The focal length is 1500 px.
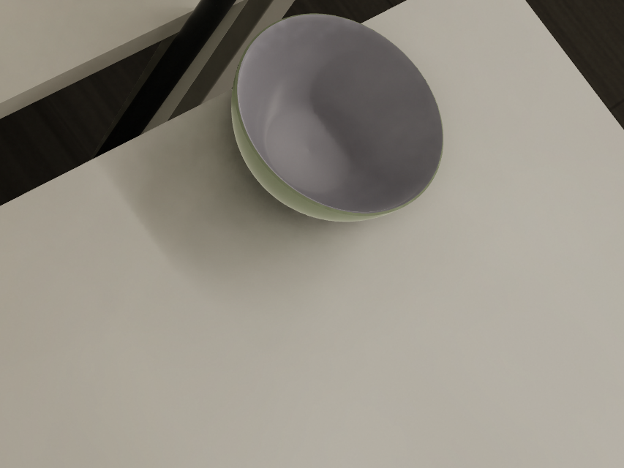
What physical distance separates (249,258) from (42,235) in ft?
0.393

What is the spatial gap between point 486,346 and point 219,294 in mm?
169

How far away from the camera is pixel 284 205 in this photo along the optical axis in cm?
88.2

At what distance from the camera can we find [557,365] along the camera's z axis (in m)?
0.913

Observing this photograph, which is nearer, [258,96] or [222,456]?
[222,456]

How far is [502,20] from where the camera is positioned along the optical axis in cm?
101.5

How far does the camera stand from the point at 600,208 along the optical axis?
98.0cm

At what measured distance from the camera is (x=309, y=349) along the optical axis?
2.783 ft

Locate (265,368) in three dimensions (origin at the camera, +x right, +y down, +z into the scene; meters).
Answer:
(-0.026, 0.074, 0.832)

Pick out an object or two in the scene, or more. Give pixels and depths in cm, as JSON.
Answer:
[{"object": "bowl", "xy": [337, 74], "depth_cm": 91.0}]

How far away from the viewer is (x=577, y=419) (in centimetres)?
90.3

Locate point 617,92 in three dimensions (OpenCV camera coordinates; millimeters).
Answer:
(422, -196, 2078)

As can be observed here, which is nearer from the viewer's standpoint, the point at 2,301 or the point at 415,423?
the point at 2,301

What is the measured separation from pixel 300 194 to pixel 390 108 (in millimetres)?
116

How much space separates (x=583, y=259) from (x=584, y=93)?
0.416ft

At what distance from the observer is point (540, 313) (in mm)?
925

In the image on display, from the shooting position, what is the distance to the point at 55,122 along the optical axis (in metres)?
1.701

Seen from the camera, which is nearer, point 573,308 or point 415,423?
point 415,423
